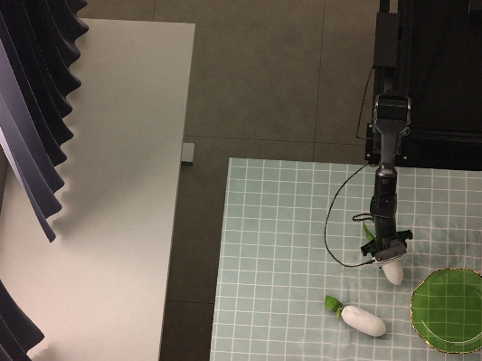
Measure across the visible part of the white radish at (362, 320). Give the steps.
True size: about 18.6 cm
Endpoints: (324, 301), (385, 332)
Size in pixels = sqrt((385 - 324)^2 + (332 - 301)^2) = 68 px
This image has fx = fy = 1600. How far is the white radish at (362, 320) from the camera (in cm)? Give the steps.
Depth = focal length * true size / size in pixels = 1600 * 18.6 / 68 = 437.6 cm
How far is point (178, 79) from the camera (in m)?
4.731
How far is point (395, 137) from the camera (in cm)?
414.4
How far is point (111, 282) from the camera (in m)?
4.478
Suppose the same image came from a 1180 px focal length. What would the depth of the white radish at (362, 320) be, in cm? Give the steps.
Depth = focal length * true size / size in pixels = 1180 * 18.6 / 68 = 322.8 cm
